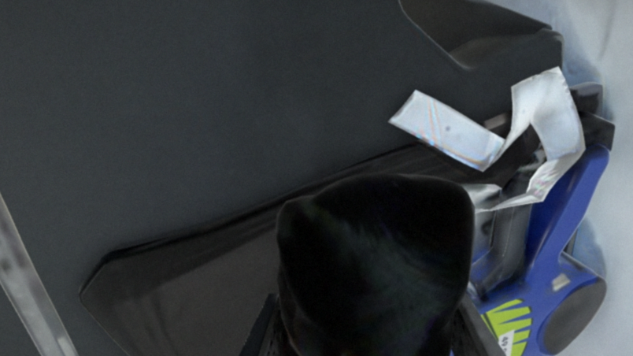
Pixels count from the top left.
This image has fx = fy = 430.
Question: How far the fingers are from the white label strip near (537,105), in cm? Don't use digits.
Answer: fifteen centimetres

